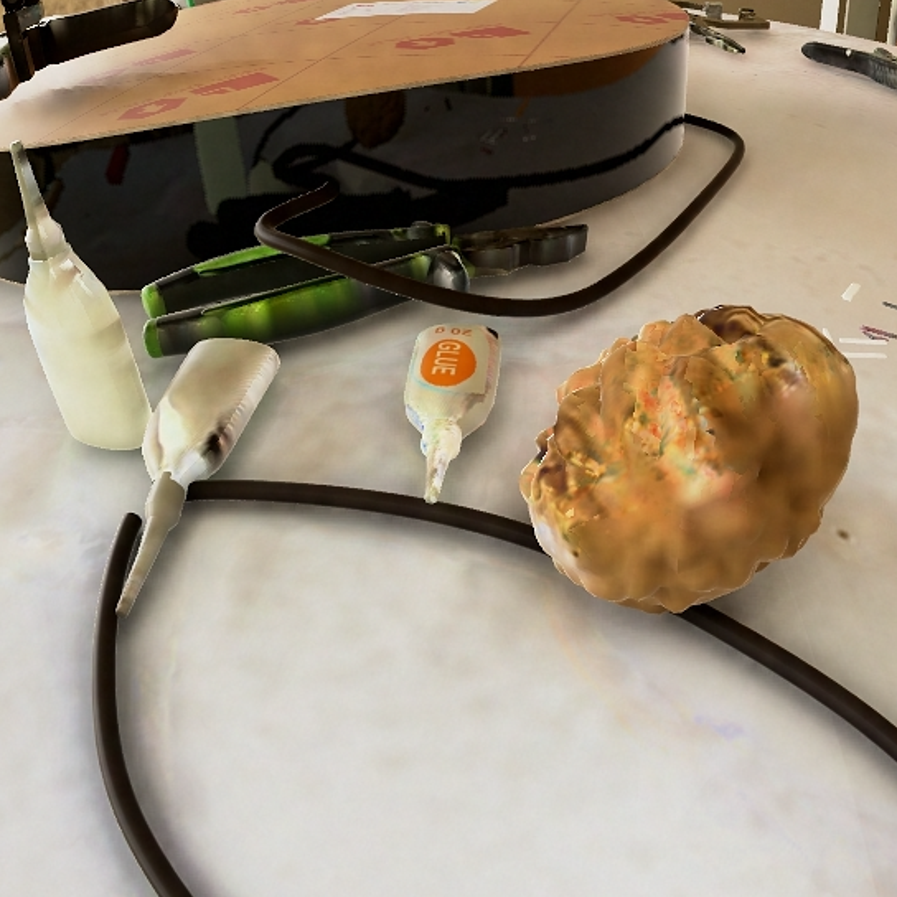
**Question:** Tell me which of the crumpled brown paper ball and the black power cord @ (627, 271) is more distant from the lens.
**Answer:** The farther one is the black power cord.

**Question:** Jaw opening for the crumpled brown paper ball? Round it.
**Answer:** About 6 cm, judging by the image.

